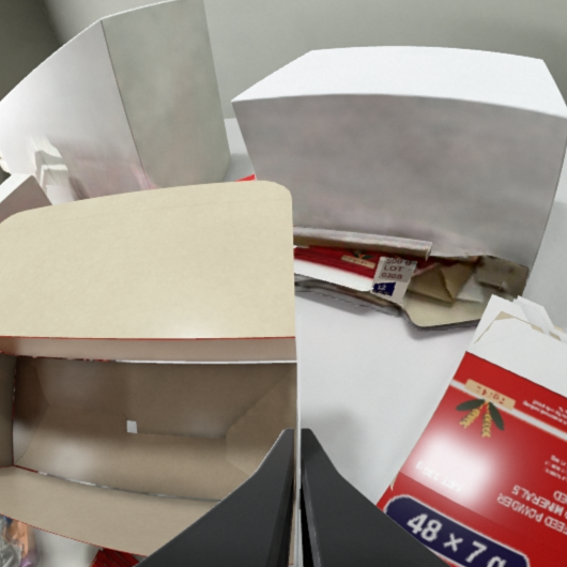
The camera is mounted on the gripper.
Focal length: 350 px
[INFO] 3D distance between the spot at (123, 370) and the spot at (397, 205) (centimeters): 29
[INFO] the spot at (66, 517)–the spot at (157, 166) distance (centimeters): 33
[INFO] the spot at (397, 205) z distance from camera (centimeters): 34
